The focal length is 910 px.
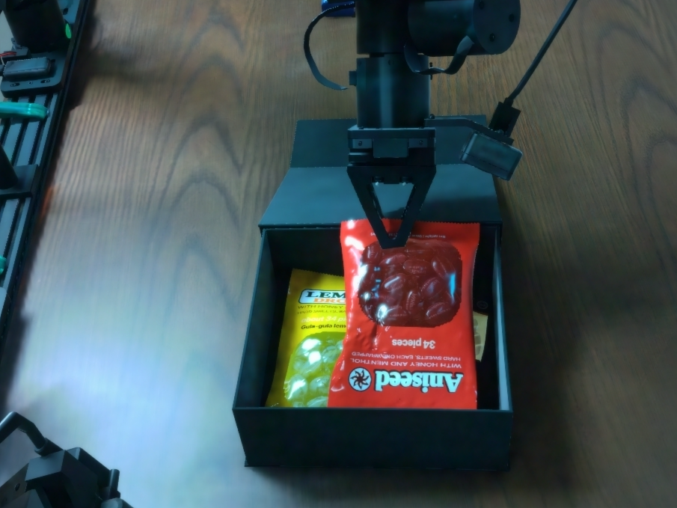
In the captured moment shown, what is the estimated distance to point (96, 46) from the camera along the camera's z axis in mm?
1124

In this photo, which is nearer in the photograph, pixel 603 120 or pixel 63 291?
pixel 63 291

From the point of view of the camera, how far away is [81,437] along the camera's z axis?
733 mm

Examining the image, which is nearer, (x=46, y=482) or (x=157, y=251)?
(x=46, y=482)

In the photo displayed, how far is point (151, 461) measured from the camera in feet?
2.337

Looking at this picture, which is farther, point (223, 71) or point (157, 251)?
point (223, 71)

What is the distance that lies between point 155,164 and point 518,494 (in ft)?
1.681

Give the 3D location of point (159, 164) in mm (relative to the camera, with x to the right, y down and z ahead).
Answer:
(-188, -94, 959)

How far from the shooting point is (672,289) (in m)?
0.785

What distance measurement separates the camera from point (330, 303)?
2.512 feet

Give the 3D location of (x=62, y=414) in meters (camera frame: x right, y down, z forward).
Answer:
(-0.228, 0.133, 0.750)

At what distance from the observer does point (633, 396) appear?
2.348ft

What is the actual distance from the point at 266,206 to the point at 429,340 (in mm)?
277

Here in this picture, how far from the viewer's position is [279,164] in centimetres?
94.1

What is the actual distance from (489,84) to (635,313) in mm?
341

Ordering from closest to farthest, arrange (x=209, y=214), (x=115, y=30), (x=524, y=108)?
(x=209, y=214) → (x=524, y=108) → (x=115, y=30)

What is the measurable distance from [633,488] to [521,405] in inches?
4.03

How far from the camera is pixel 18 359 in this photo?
0.794m

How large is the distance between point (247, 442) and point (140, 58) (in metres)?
0.590

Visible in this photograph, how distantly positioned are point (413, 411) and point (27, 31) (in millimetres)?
688

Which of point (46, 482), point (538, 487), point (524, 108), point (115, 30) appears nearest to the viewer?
point (46, 482)

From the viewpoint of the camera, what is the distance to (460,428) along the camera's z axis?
2.106 feet

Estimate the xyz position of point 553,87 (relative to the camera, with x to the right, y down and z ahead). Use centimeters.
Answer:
(23.2, -18.0, 99.0)
